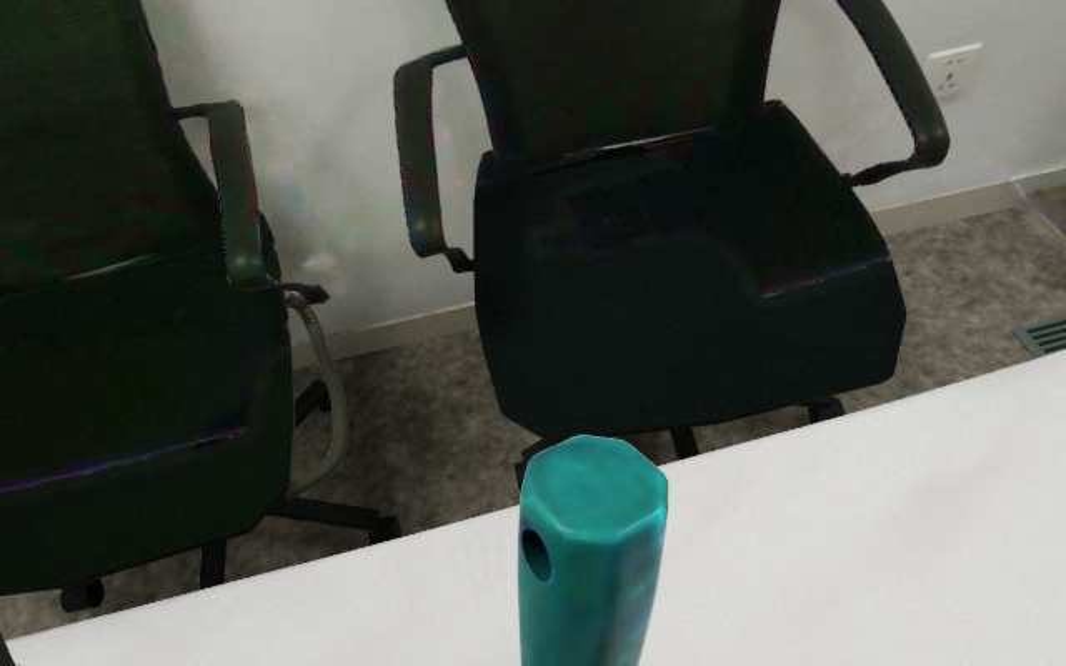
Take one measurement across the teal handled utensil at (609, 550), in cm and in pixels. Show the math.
Real span ≈ 2.3 cm
Edge pixels: (518, 550), (662, 550)
Span in pixels = 662 - 518 = 144 px
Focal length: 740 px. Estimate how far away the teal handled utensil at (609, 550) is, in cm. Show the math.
Distance from the camera = focal length · real span / span in pixels = 740 · 2.3 / 144 = 11.8 cm
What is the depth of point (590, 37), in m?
0.97
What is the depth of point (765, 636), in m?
0.45
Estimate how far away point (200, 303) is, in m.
1.08
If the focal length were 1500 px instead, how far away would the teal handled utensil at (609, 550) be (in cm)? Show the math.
Distance from the camera = focal length · real span / span in pixels = 1500 · 2.3 / 144 = 24.0 cm
